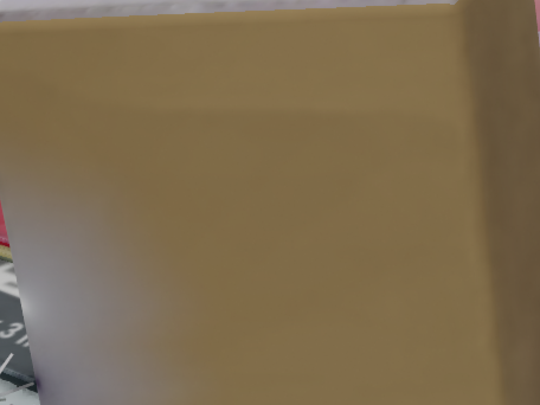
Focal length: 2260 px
3D dist the spot at (155, 274) to the brown cardboard box seen at (364, 240): 0.042 meters.
the brown cardboard box seen at (364, 240) depth: 0.413 meters.
the spot at (155, 216) observed depth: 0.422 meters.
sensor-to-spot at (185, 293) distance: 0.427 meters.
the spot at (155, 274) camera range: 0.427 meters.
the spot at (444, 14) depth estimate: 0.391 meters.
